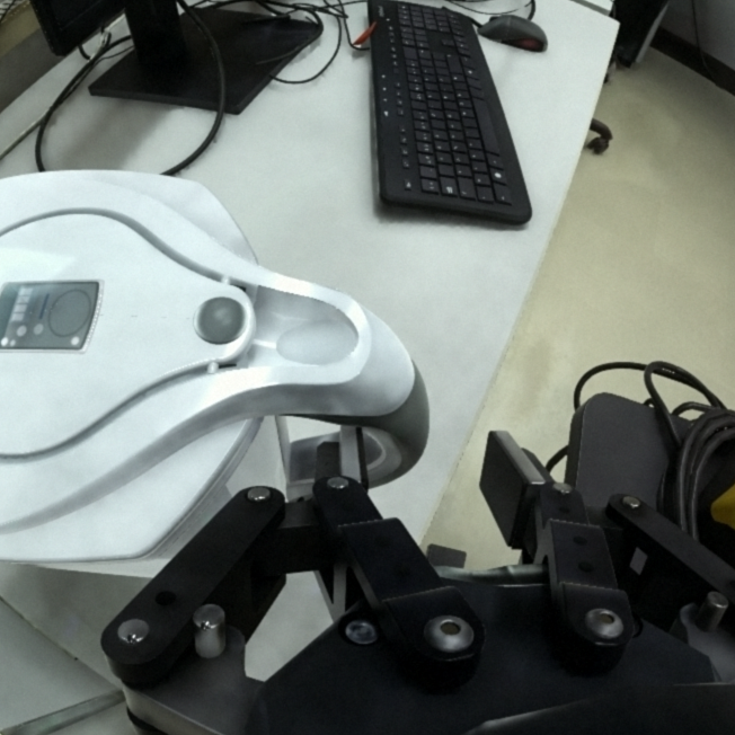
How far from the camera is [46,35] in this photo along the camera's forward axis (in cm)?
30.4

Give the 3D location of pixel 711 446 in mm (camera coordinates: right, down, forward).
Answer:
(216, 42, 270)

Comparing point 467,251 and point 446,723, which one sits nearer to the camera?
point 446,723

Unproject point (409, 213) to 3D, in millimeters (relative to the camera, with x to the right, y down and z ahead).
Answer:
(42, -151, 489)

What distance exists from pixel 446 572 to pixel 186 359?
81mm

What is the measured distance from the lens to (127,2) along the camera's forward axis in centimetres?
35.7

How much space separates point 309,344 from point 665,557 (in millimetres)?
108

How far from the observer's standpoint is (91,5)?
322 millimetres

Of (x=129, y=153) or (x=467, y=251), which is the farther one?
(x=129, y=153)

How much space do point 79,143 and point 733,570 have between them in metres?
0.692

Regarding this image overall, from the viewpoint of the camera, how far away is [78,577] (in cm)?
32.3

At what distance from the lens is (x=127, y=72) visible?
571 mm

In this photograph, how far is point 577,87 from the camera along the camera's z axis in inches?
24.91

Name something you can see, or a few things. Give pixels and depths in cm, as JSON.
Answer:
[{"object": "cable", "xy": [183, 5], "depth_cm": 45.9}, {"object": "black keyboard", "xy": [422, 129], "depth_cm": 50.8}, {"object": "computer mouse", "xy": [530, 35], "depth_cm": 63.8}]

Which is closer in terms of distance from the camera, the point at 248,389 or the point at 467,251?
the point at 248,389

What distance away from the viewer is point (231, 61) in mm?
579

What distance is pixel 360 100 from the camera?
56.7 centimetres

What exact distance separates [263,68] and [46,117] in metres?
0.285
